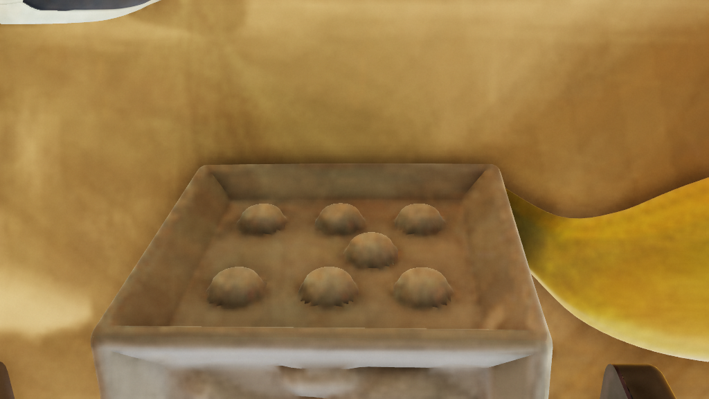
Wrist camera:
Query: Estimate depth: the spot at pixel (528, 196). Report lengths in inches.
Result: 5.9 in
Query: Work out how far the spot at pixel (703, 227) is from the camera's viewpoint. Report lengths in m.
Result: 0.125 m
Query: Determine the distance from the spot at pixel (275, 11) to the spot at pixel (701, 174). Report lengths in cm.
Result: 8.6 cm
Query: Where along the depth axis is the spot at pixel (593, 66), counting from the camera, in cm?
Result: 14.4 cm
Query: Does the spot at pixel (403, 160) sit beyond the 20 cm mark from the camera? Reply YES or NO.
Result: NO
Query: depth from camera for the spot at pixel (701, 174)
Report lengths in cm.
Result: 14.9 cm
